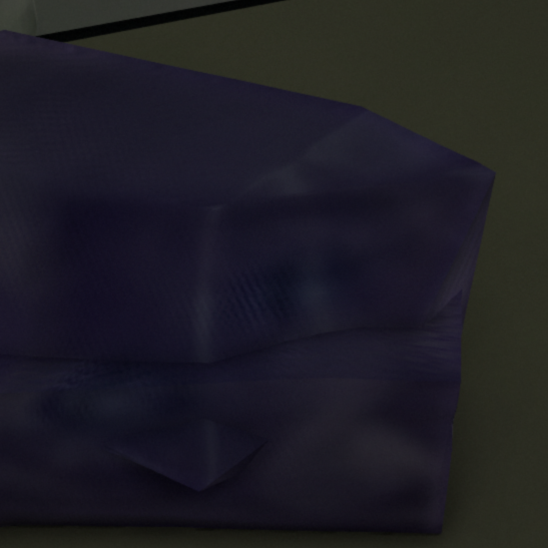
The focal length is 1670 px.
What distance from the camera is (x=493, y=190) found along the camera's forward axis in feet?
1.460

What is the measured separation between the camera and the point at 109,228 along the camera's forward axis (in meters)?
0.325

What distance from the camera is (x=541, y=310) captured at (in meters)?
0.399

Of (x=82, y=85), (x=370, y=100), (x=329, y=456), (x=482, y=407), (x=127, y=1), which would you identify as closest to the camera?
(x=329, y=456)

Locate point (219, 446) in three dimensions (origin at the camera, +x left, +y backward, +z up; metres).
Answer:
(0.010, -0.319, -0.033)

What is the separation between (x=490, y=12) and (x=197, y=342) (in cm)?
24.8

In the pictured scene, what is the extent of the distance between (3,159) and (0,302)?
2.9 centimetres

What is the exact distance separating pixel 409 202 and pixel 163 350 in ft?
0.191

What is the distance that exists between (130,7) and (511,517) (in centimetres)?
49.8

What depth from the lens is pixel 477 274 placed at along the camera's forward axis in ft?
1.350

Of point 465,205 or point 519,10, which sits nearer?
point 465,205

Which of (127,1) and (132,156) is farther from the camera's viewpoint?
(127,1)

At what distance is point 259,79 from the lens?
0.495 m

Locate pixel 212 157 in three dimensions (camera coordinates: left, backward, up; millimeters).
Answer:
(12, -333, 23)

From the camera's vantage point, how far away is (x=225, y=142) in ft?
1.099

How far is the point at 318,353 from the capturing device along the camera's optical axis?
32.7cm

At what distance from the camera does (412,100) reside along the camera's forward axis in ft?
1.594
